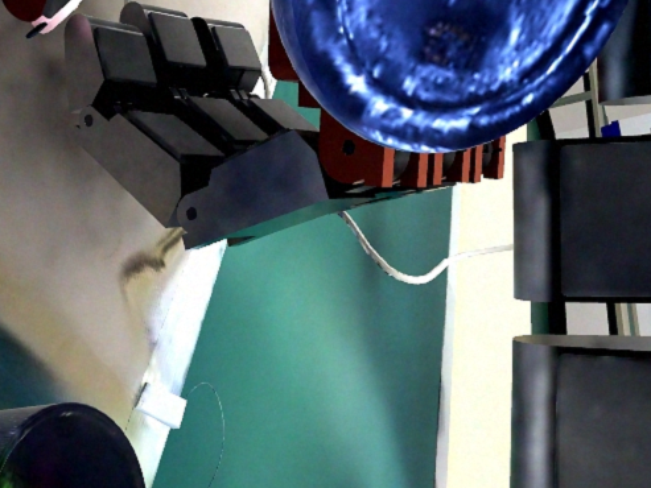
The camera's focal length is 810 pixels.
**Question:** Tell me the distance between the spot at pixel 82,464 and the white cord @ 404,277. Tell me briefly.
**Answer:** About 17.3 cm, straight-line.

**Question:** Given the spot at pixel 82,464 and the white cord @ 404,277, return the one farther from the camera. Answer in a sentence.
**Answer:** The more distant is the white cord @ 404,277.

**Question:** what's the real distance the spot at pixel 230,98 to the spot at pixel 116,409
Tell me briefly.
**Answer:** approx 15.0 cm

**Question:** Estimate the camera's range to the spot at pixel 116,409. Answer in a sentence.
**Answer:** The depth is 35.2 cm.

**Question:** Figure out the depth difference between the spot at pixel 454,228 and the closer spot at pixel 89,73
Answer in a sentence.
**Answer:** It's 66.9 cm farther away.

